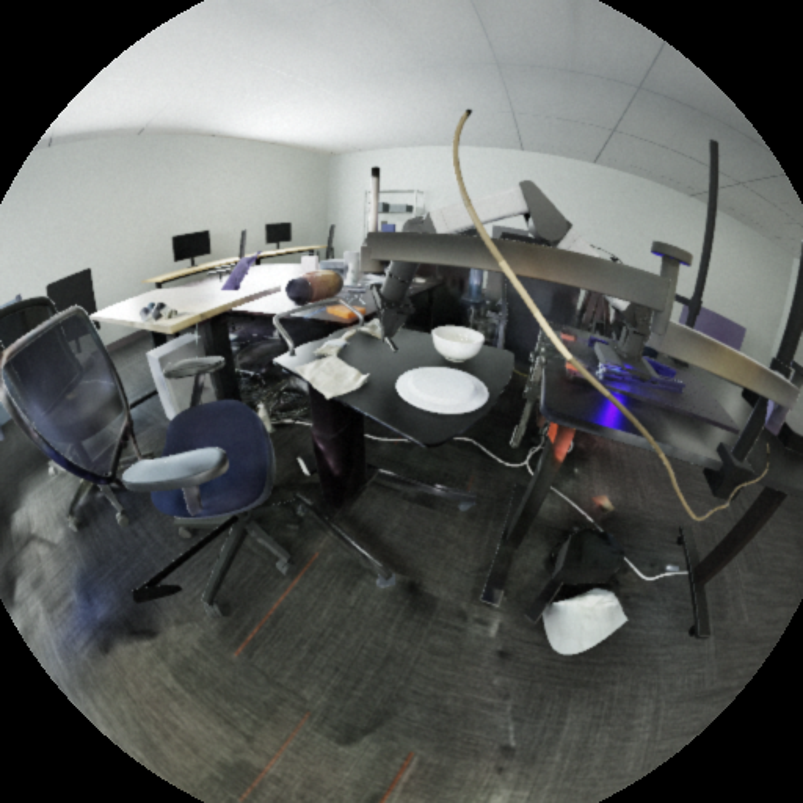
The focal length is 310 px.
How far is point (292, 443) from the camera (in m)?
1.513
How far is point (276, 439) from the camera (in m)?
1.524
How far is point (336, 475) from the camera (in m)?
0.976
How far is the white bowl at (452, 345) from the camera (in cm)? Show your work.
True size ≈ 11.4 cm
Edges: (434, 344), (482, 344)
Size in the image = 482 - 434 = 48 px
Depth = focal length · true size / size in the image = 310 · 11.4 / 48 = 73.6 cm
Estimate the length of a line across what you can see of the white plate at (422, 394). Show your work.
True size ≈ 19.1 cm
Edges: (397, 390), (487, 390)
Size in the image = 487 - 397 = 90 px
